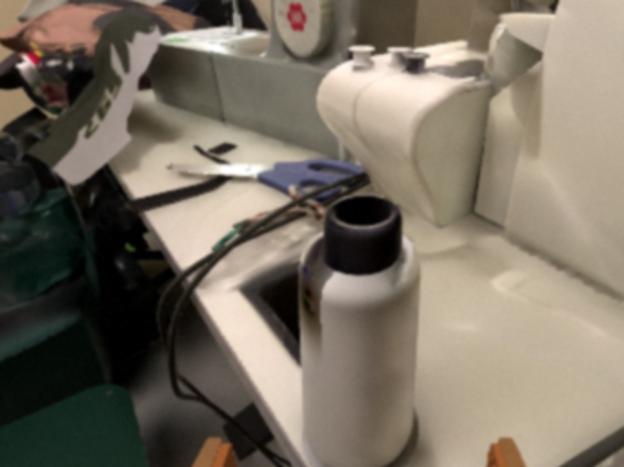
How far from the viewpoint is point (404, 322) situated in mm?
130

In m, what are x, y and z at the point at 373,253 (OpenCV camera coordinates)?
(0.020, 0.006, 0.122)

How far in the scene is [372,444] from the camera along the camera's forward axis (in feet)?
0.513

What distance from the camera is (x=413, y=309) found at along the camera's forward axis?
133 mm

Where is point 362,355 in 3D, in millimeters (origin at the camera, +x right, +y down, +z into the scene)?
(17, 40, 131)

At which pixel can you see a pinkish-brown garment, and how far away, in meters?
(77, 33), 0.924 meters

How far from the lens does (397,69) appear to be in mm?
303

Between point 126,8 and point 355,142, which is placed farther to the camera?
point 126,8

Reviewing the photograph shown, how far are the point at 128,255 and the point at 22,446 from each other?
0.492 metres

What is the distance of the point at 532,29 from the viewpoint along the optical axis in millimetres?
237

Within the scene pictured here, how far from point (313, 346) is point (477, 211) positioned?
243 millimetres

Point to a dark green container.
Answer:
(48, 360)

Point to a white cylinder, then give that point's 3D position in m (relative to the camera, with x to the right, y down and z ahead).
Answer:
(337, 273), at (0.009, 0.013, 0.125)

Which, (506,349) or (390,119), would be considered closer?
(506,349)

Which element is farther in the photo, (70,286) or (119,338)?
(119,338)

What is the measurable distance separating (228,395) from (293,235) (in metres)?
0.891

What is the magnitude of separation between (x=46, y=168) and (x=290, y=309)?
1.016m

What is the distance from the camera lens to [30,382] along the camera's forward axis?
91.4cm

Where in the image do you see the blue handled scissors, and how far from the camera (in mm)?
[273,171], 423 mm

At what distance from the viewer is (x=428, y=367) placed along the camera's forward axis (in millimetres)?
216

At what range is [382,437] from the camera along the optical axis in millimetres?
156
